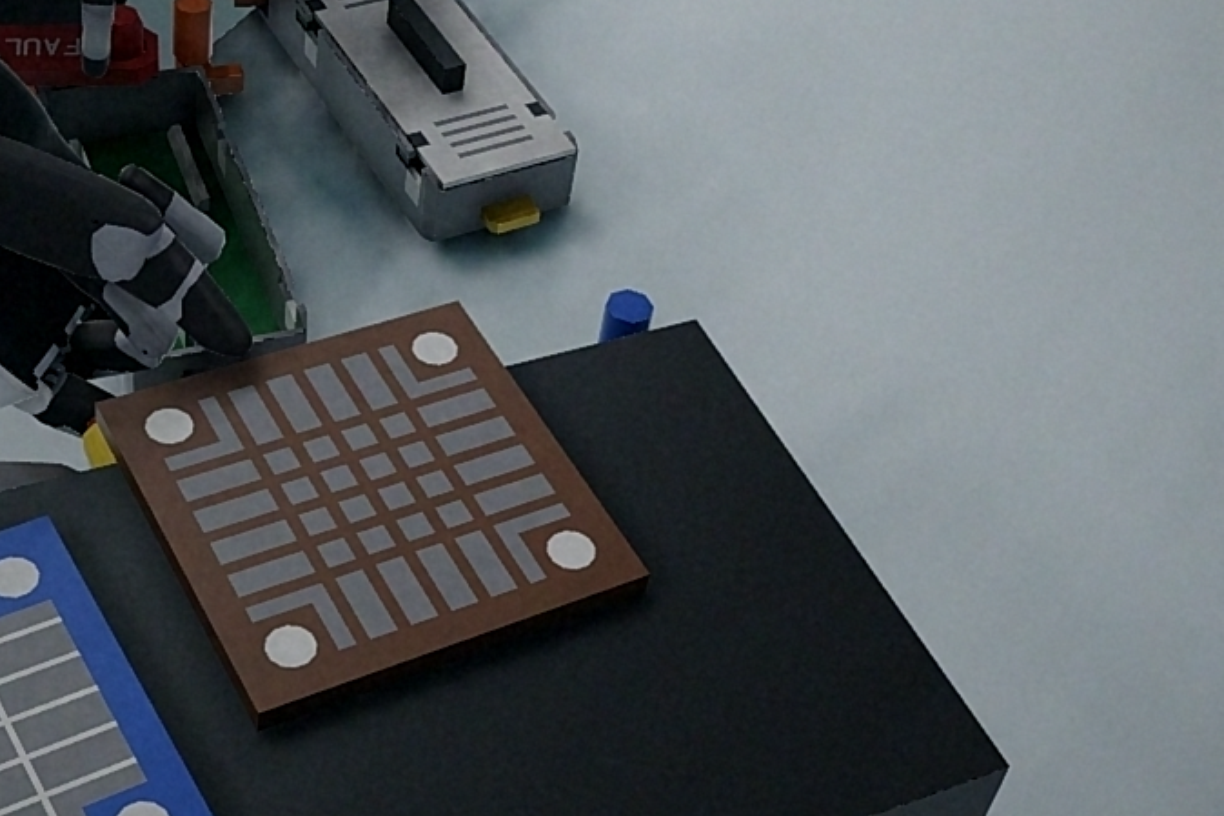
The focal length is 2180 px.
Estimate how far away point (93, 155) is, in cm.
88.8
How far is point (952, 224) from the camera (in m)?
0.928
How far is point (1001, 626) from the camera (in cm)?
77.3
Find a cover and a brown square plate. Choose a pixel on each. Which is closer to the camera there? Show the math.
Cover: at (436, 97), depth ~ 89.5 cm
Brown square plate: at (398, 529), depth ~ 59.8 cm
Comparison: 59.8 < 89.5
Closer: brown square plate
